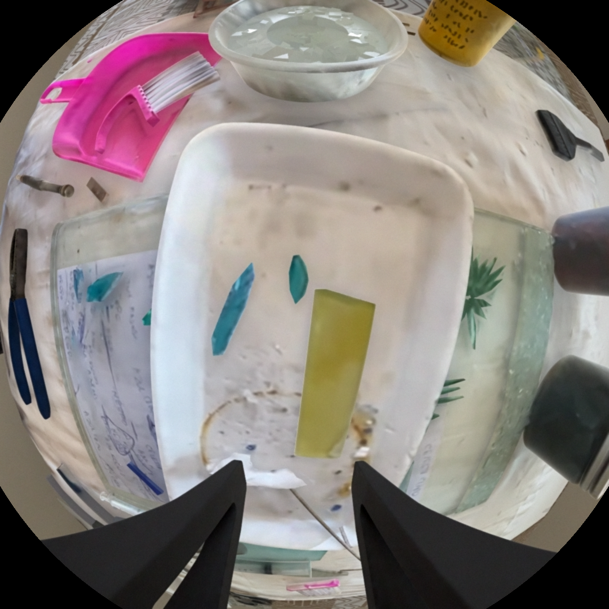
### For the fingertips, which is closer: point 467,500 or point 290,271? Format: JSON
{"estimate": "point 290,271"}

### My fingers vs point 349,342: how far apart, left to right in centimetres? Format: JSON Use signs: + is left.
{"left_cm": -2.4}

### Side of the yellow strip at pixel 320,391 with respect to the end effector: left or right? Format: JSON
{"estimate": "right"}

